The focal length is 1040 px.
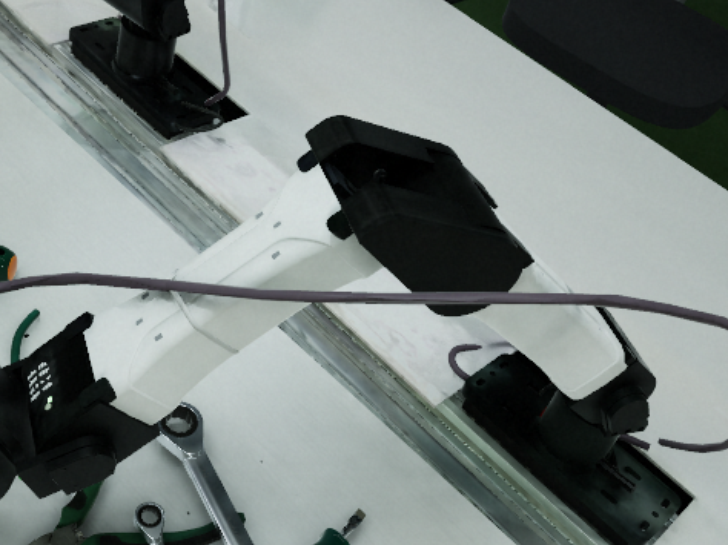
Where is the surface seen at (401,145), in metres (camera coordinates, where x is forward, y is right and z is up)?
(0.619, 0.022, 0.076)

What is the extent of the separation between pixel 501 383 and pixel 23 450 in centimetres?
46.9

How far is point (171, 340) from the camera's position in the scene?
594 millimetres

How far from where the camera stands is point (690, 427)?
99.7 cm

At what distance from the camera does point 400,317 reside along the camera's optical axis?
1000 millimetres

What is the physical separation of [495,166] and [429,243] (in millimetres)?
664

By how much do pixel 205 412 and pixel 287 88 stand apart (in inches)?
19.35

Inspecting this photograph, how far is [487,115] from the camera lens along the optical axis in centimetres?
129.2

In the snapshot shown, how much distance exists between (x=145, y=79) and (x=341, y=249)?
0.62m

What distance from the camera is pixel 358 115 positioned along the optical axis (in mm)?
1222

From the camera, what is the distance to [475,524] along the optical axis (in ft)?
2.83

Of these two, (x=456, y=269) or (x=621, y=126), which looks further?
(x=621, y=126)

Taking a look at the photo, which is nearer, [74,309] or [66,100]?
[74,309]

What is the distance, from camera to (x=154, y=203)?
106.7 centimetres

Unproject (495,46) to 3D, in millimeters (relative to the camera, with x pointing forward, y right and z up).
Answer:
(1421, 178, 307)

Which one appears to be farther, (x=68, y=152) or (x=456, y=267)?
(x=68, y=152)

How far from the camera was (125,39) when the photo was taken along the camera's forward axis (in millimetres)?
1094

